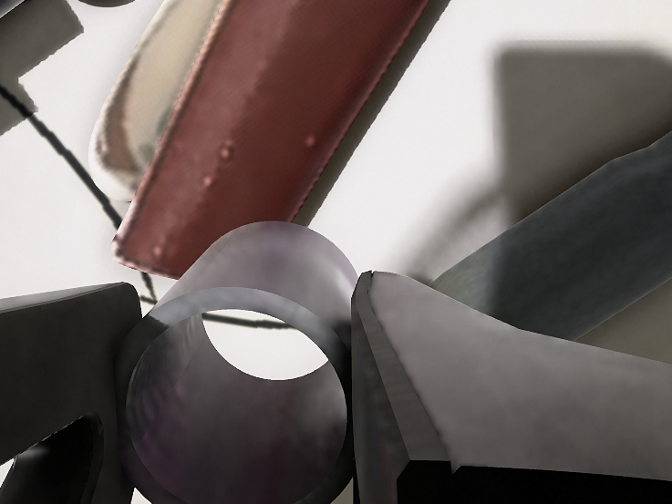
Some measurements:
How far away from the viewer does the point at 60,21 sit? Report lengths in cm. 15.6
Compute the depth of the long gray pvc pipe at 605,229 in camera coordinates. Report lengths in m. 0.142
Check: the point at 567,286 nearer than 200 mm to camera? yes
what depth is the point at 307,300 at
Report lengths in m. 0.069
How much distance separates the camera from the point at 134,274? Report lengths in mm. 168
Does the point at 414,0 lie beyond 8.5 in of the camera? no
